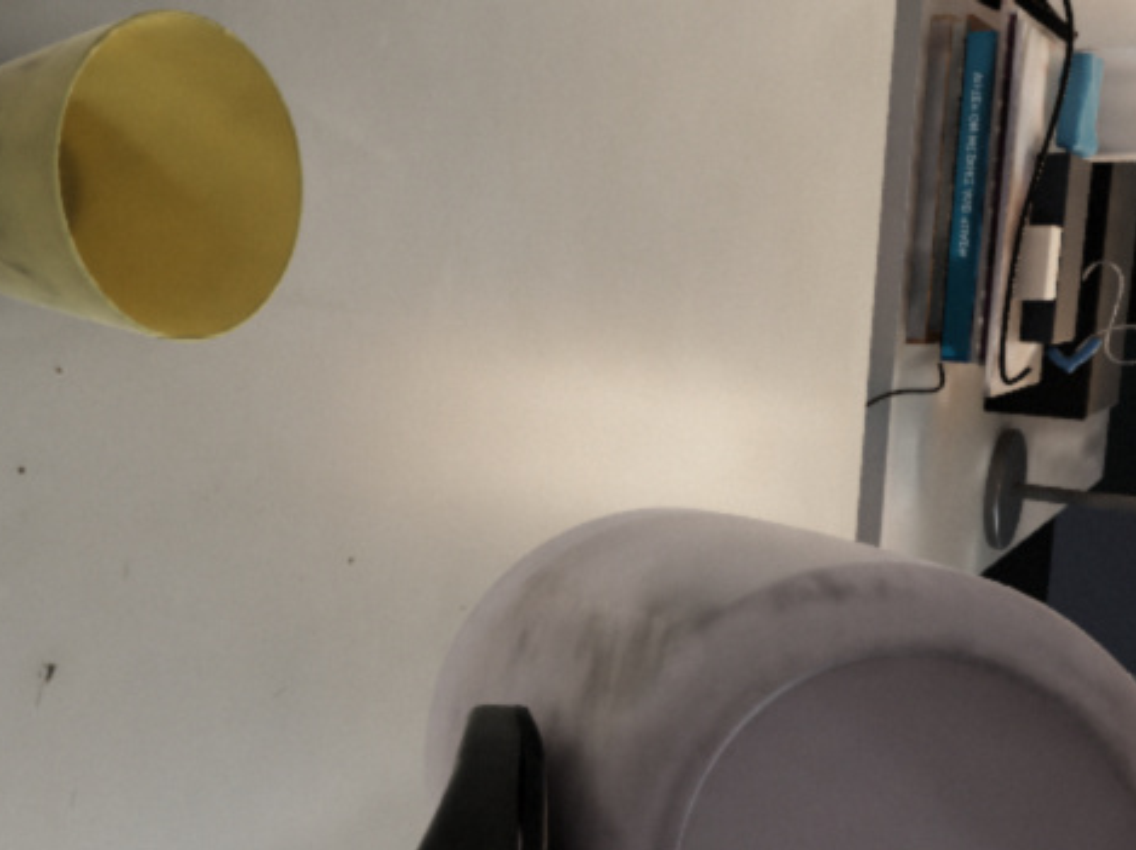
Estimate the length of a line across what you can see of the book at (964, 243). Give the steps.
True size ~ 26.7 cm
Edges: (954, 362), (983, 31)
Size in pixels = sqrt((983 - 954)**2 + (362 - 31)**2) = 332 px
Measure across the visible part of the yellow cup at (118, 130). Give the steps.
True size ~ 7.2 cm
Edges: (68, 314), (151, 9)
Size in pixels = sqrt((151 - 68)**2 + (314 - 9)**2) = 316 px
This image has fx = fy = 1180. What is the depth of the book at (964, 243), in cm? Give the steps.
Depth = focal length * true size / size in pixels = 1180 * 26.7 / 332 = 94.9 cm
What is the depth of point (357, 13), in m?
0.435
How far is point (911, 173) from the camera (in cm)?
98.3
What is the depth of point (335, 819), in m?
0.475
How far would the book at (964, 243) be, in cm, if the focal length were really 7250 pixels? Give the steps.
Depth = focal length * true size / size in pixels = 7250 * 26.7 / 332 = 583.1 cm
